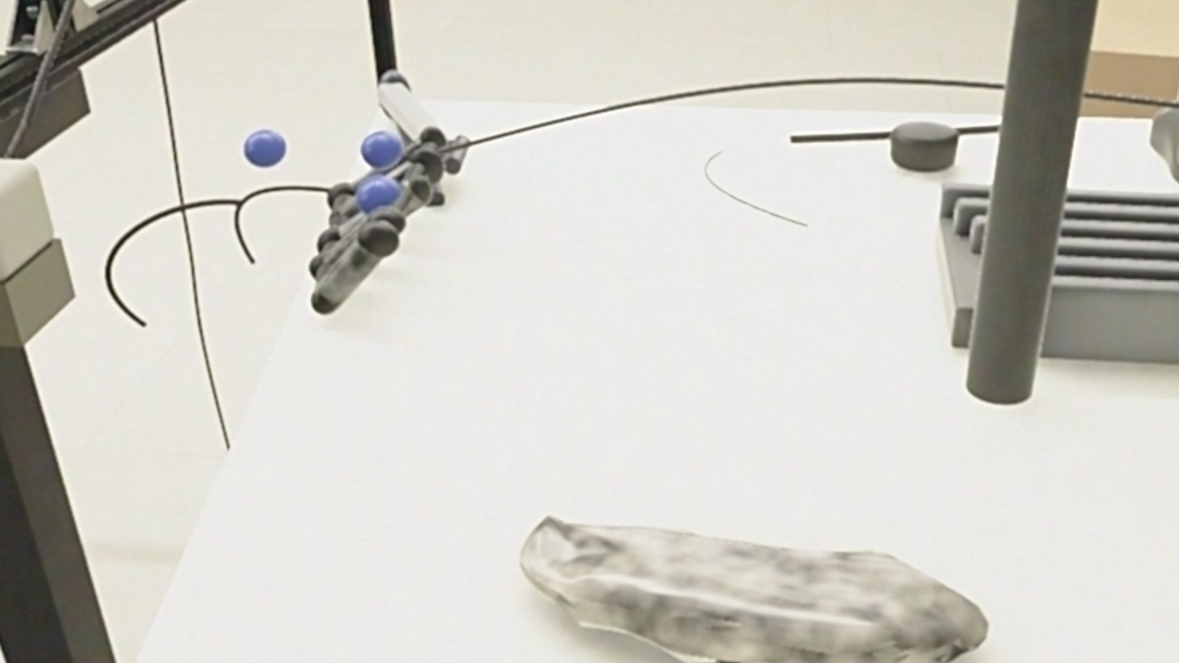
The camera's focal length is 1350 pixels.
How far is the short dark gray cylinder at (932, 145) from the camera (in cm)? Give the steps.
Real span: about 3.9 cm
Endpoints: (889, 145), (959, 145)
Span in the image = 959 - 889 = 70 px
Distance from the camera = focal length * real span / span in the image = 1350 * 3.9 / 70 = 75.2 cm
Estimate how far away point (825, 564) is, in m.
0.415
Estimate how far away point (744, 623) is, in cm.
39.0
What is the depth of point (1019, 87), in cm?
47.5
